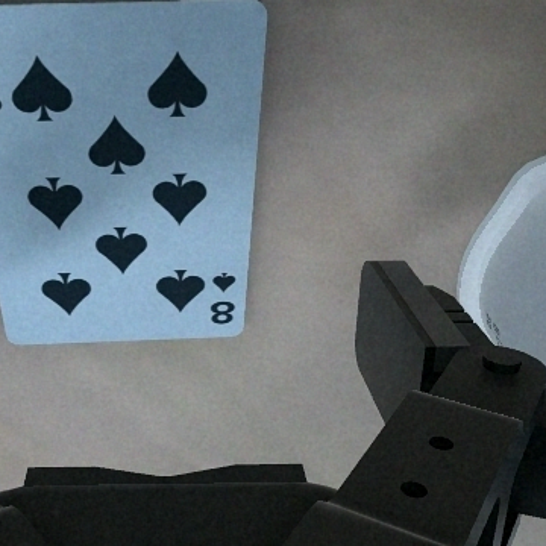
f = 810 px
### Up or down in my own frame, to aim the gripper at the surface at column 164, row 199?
Up.

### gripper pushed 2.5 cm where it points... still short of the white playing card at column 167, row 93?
No.

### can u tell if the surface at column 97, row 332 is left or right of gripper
Left.

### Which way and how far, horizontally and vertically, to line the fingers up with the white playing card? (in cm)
Right 0.1 cm, up 3.8 cm.

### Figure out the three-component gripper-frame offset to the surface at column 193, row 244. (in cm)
Right 0.7 cm, up 0.3 cm, forward 2.6 cm.

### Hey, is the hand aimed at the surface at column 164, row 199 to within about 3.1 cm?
Yes.

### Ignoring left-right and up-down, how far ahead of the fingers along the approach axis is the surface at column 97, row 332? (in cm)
3.5 cm.

